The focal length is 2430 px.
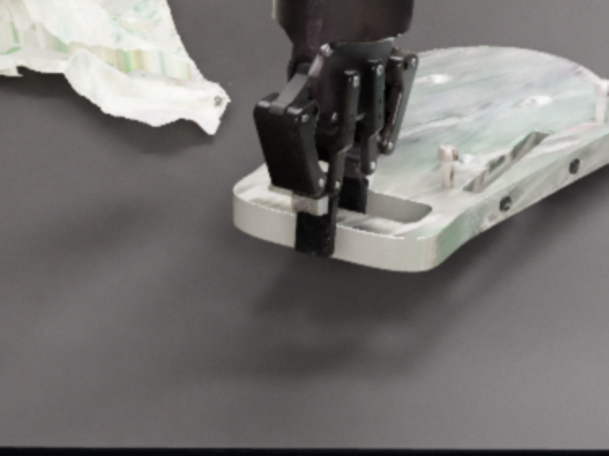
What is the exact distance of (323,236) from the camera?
1315 millimetres

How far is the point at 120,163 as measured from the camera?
1521mm

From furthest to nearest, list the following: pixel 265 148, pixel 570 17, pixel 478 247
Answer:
pixel 570 17, pixel 478 247, pixel 265 148

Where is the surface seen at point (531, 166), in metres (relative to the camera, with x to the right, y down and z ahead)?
(0.129, -0.035, 1.387)

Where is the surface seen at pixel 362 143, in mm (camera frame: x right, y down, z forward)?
(32, -46, 1322)

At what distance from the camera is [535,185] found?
138.5 cm

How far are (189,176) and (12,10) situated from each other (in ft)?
0.698

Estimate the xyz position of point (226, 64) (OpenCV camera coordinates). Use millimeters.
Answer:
(-52, -108, 1607)

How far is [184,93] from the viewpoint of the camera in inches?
61.86

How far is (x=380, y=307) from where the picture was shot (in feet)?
4.499

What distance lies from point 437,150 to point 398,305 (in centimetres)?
9.9

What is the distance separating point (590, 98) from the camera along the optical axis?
4.839ft

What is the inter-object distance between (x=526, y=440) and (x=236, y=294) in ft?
0.706

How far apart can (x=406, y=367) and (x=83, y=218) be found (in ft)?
0.840

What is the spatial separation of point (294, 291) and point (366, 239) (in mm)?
93

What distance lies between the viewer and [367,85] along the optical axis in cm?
130.4

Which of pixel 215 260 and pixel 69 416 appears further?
pixel 215 260

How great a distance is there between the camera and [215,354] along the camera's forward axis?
1.350 meters

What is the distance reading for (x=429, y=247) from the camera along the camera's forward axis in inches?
51.57

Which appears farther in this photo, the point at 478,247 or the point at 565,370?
the point at 478,247

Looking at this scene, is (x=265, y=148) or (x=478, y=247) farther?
(x=478, y=247)

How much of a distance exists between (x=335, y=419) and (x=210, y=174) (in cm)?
25.8

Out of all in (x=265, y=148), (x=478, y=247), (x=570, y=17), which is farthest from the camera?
(x=570, y=17)
